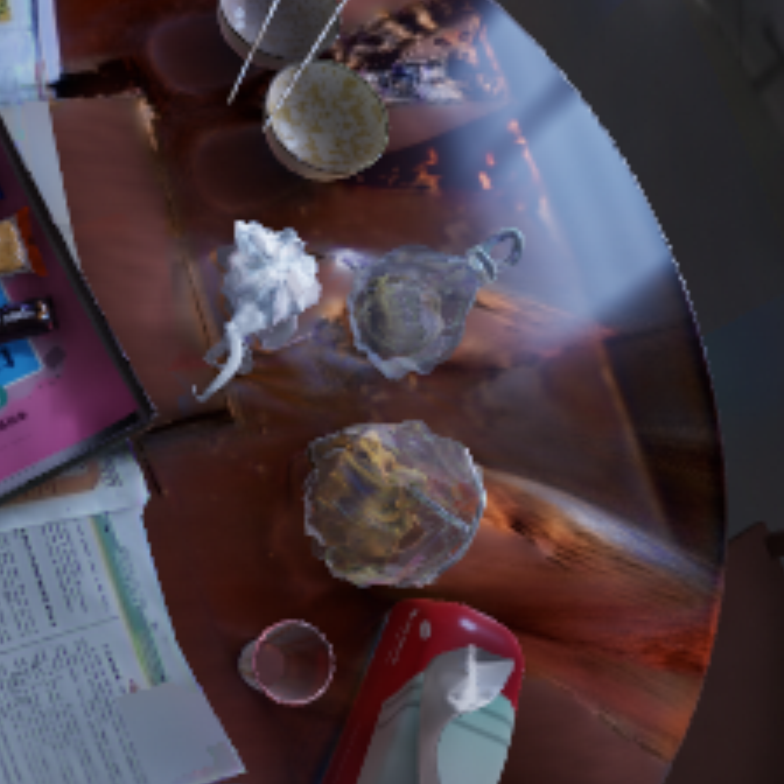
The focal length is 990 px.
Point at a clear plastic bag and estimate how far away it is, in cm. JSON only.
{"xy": [425, 313], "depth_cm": 80.7}
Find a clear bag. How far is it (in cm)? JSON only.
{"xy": [369, 516], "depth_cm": 73.2}
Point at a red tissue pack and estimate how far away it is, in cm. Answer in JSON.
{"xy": [414, 726], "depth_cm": 65.0}
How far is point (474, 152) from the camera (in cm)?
101.5
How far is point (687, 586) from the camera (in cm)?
91.4
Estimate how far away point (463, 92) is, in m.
1.042
